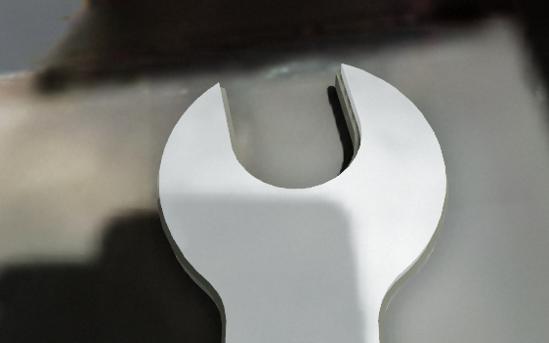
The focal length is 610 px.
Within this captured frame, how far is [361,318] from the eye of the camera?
0.095 meters

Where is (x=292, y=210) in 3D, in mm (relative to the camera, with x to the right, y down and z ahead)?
(3, 7, 105)

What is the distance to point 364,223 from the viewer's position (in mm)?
103

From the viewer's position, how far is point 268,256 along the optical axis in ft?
0.330

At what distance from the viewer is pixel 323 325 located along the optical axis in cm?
9.4

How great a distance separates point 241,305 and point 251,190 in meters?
0.021

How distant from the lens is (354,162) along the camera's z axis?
0.109 m

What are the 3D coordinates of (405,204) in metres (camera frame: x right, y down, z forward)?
(0.023, 0.006, 0.104)

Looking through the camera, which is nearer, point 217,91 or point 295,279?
point 295,279

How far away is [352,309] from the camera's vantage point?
0.095m

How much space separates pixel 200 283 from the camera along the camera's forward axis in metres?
0.103

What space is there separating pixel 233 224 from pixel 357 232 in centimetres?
2.1

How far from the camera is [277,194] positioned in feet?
0.349

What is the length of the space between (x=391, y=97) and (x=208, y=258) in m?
0.046

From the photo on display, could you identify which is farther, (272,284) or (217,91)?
(217,91)

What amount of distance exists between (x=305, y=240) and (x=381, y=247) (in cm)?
1.3

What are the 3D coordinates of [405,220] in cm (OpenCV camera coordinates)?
(2.2, 0.8, 10.3)

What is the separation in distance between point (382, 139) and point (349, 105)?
0.012m

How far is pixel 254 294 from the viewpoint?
9.7 centimetres

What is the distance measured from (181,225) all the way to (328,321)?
0.098ft
